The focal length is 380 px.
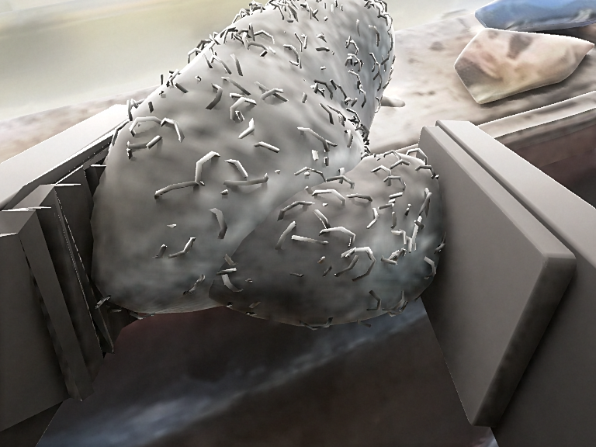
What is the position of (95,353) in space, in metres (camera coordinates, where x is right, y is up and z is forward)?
(-0.028, -0.018, 0.053)

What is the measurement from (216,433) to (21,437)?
116 mm

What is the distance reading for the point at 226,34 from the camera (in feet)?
0.222

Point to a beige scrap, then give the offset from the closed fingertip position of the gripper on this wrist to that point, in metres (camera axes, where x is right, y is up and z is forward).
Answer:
(497, 61), offset (0.083, 0.057, 0.075)

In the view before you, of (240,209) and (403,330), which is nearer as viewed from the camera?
(240,209)

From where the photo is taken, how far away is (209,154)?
0.049m

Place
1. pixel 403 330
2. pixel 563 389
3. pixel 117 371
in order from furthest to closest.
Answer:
1. pixel 403 330
2. pixel 117 371
3. pixel 563 389

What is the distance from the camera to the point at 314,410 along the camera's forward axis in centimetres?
15.8

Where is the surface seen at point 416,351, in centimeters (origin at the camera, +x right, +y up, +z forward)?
(5.3, -5.7, 17.2)

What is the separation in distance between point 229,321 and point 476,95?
0.131 m

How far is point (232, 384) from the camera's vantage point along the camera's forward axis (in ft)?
0.477

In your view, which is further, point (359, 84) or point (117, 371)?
point (117, 371)

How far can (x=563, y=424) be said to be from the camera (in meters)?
0.037

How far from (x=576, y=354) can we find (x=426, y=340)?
0.478 feet

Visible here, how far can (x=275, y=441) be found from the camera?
0.155 meters

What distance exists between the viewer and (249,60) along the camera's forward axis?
0.063 meters

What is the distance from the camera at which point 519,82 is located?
156mm

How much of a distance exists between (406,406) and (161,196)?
0.555 feet
